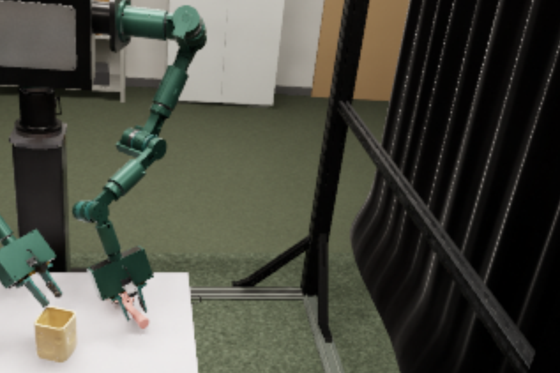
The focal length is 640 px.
- Tell me the width of the beige ceramic cup at (59, 326) in the real world. (in m)
- approximately 0.10 m
- In this picture, how far from the camera is the beige ceramic cup at (59, 326), in m?
- approximately 1.65 m
